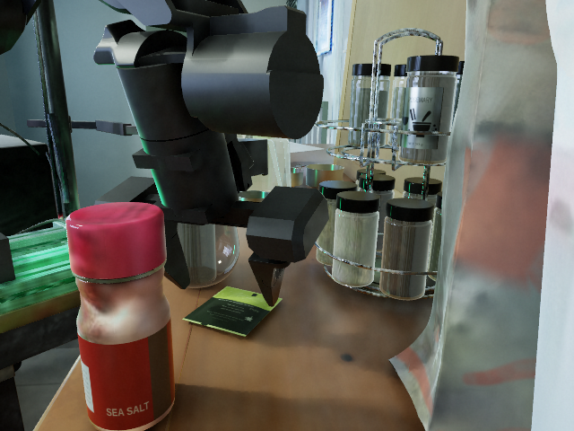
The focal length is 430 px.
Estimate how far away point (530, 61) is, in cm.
21.8
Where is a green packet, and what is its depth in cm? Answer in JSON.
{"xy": [221, 311], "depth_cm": 39.3}
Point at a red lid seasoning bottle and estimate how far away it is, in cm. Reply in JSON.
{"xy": [139, 360], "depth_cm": 24.5}
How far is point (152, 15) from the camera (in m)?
0.226
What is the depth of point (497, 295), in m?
0.225
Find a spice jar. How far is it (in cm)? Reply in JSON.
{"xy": [352, 226], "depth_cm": 40.8}
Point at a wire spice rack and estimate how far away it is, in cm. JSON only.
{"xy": [419, 30], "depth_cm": 39.5}
